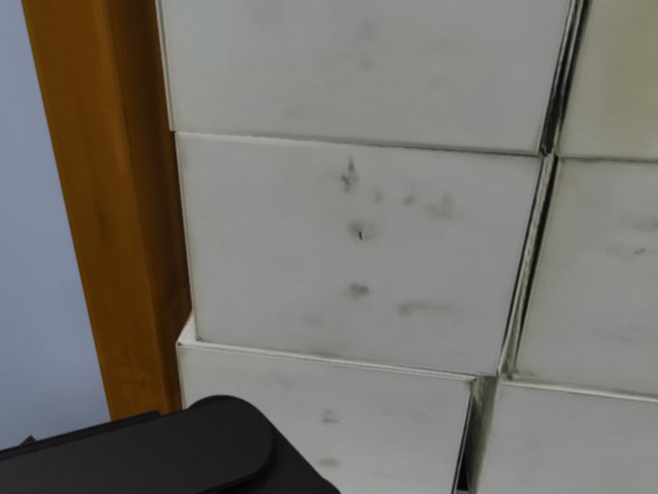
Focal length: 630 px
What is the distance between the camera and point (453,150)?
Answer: Point (453,150) sits about 480 mm away.
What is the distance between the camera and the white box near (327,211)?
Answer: The white box near (327,211) sits about 520 mm away.
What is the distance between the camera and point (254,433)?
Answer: Point (254,433) sits about 321 mm away.
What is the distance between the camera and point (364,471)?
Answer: Point (364,471) sits about 662 mm away.
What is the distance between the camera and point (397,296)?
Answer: Point (397,296) sits about 553 mm away.
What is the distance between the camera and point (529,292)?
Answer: Point (529,292) sits about 541 mm away.
